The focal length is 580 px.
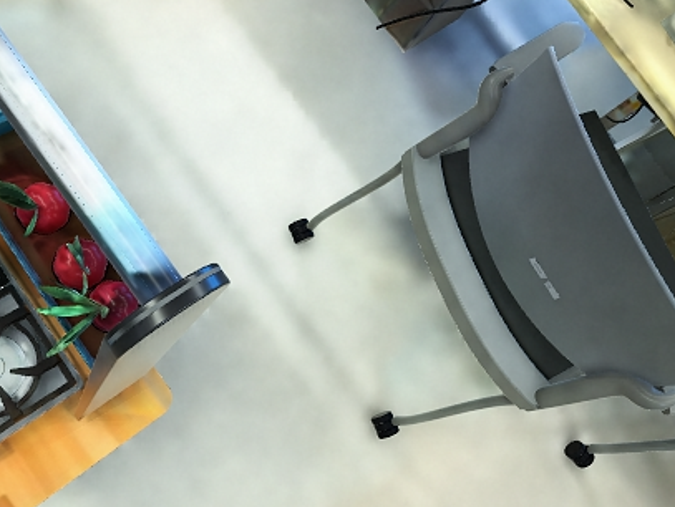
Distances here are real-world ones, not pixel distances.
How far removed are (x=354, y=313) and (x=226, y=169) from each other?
0.477m

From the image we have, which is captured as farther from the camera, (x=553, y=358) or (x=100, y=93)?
(x=100, y=93)

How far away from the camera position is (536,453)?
1535mm

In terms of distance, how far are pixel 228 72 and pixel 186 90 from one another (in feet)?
0.423

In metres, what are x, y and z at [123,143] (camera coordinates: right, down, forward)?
(-0.508, -0.262, 1.321)

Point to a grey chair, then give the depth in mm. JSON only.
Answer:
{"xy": [561, 257], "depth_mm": 865}

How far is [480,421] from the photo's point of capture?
1.495m

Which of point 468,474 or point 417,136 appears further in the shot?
point 417,136

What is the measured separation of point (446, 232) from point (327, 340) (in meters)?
0.475

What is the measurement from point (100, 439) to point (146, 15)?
118.0 centimetres

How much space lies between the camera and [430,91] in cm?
174.3

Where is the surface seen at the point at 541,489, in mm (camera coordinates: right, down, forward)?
(506, 595, 1510)

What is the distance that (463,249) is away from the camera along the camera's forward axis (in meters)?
1.049

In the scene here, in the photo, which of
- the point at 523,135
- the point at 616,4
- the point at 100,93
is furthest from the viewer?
the point at 100,93

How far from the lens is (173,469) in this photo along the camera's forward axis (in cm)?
116.6

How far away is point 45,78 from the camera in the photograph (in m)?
1.289

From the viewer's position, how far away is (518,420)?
1.541 m

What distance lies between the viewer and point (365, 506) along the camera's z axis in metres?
1.313
